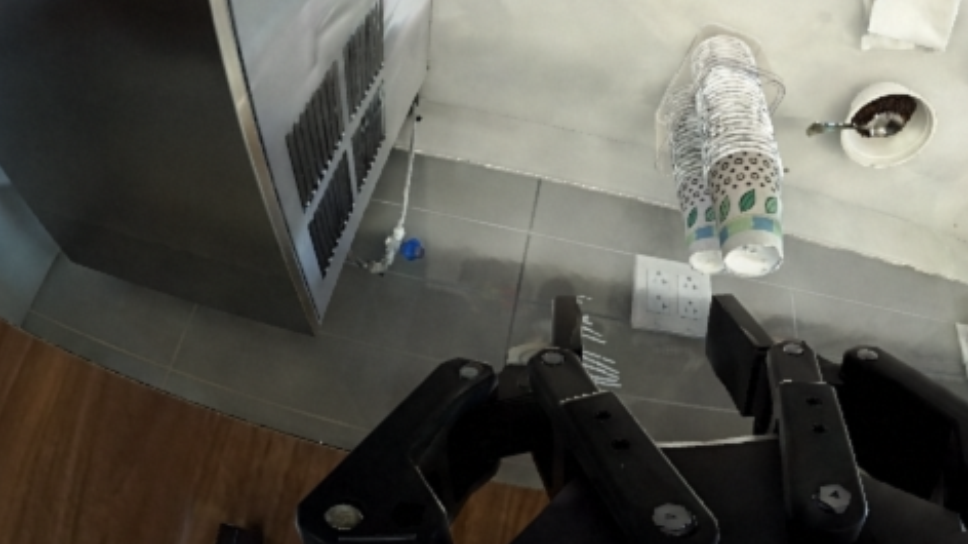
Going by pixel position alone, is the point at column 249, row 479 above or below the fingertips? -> below
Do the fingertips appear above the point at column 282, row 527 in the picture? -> yes
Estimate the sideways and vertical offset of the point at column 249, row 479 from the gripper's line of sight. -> left: 0.171 m and down: 0.096 m
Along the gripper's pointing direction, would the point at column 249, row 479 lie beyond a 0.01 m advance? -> yes
